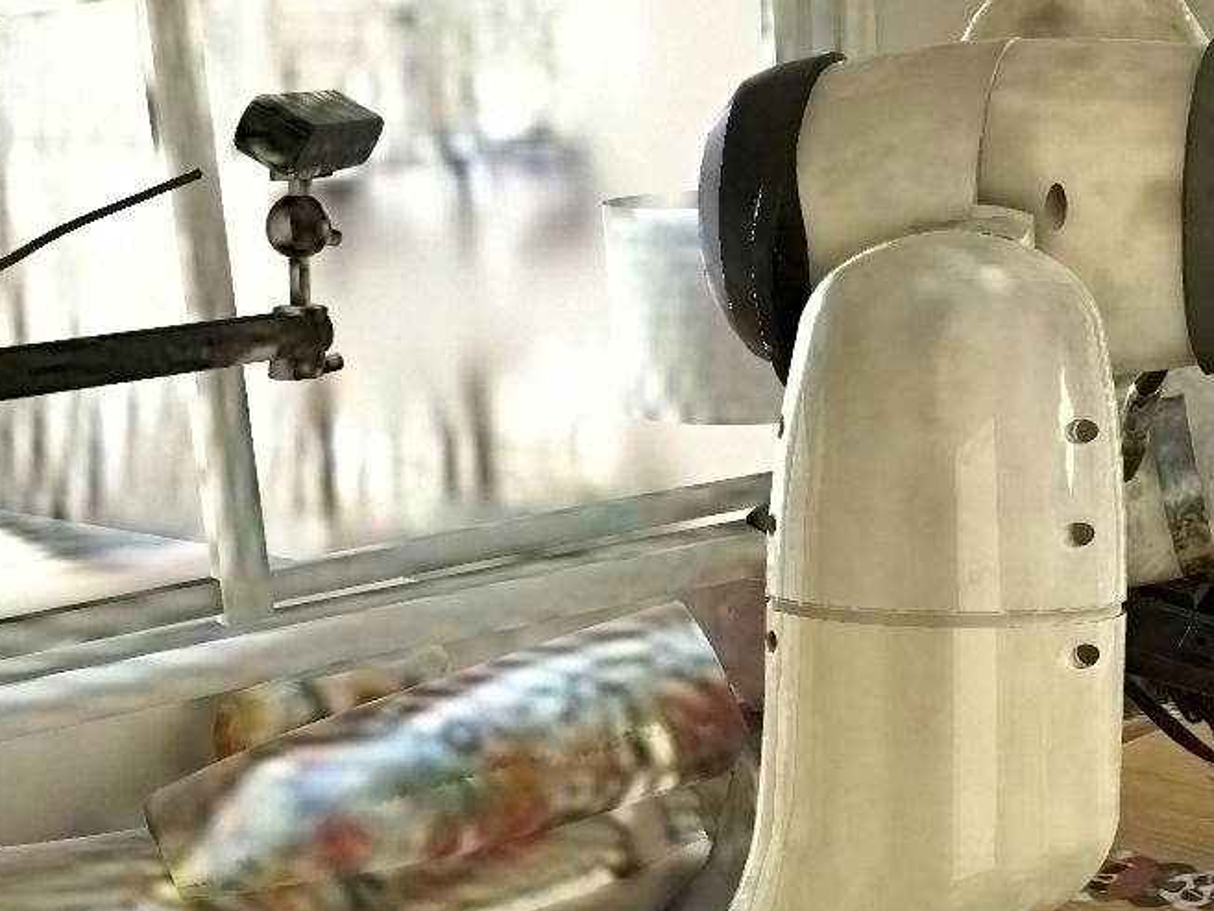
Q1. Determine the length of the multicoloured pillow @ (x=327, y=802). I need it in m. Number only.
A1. 0.65

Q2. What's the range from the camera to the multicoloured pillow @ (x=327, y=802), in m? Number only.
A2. 2.24

